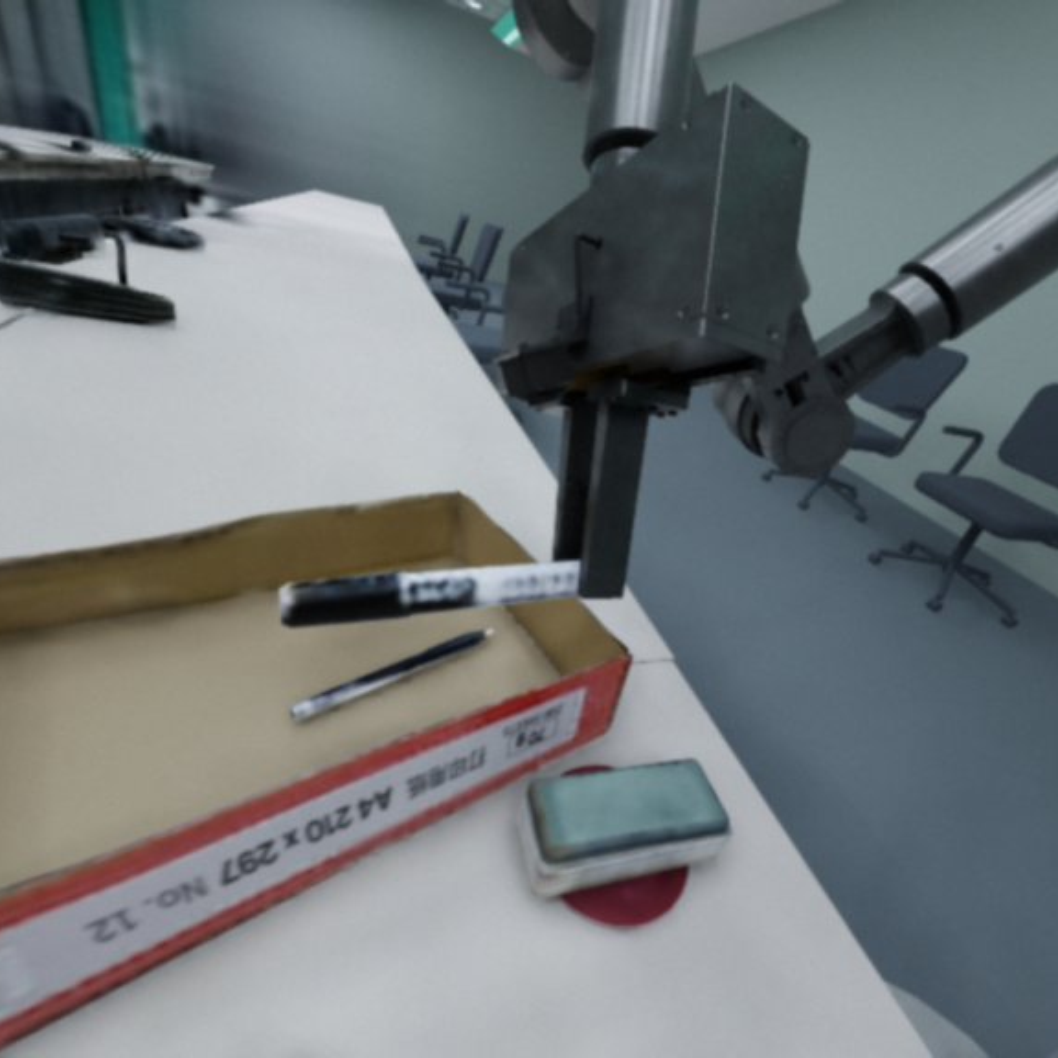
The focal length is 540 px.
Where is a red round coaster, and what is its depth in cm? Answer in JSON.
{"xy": [652, 904], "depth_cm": 27.5}
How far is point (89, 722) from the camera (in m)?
0.290
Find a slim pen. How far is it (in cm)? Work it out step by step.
Position in the image: (390, 671)
Edge pixels: (290, 714), (492, 630)
Size in the image = sqrt((492 - 290)^2 + (714 - 630)^2) = 219 px
Real size ≈ 14.5 cm
Distance = focal length * real size / size in the image = 540 * 14.5 / 219 = 35.8 cm
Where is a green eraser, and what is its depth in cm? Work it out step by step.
Position in the image: (618, 812)
Edge pixels: (520, 843), (717, 798)
Size in the image = sqrt((717 - 520)^2 + (843 - 798)^2) = 202 px
Real size ≈ 11.1 cm
Distance = focal length * real size / size in the image = 540 * 11.1 / 202 = 29.7 cm
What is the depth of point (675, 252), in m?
0.191
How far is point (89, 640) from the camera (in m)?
0.334
